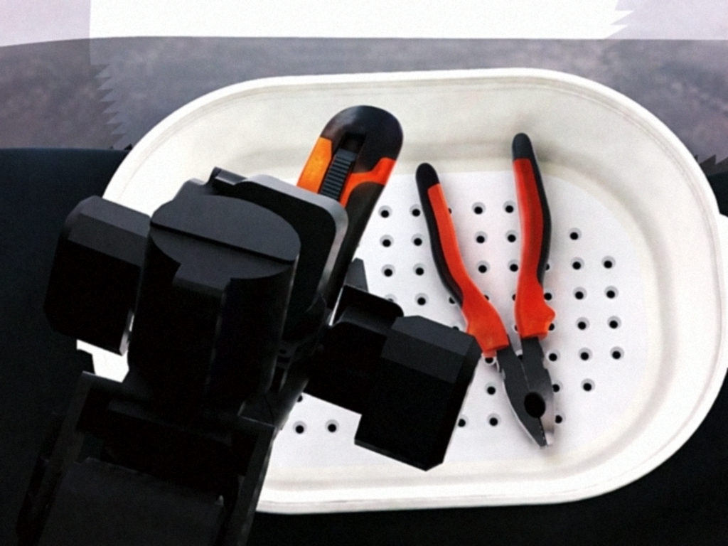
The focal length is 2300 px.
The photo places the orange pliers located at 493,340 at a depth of 44.2 inches.
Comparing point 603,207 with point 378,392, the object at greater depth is point 603,207.
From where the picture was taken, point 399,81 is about 44.8 inches away.
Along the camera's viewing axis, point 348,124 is 41.0 inches out.
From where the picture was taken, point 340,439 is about 44.4 inches away.
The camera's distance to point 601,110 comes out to 45.1 inches.
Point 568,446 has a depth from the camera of 44.4 inches.
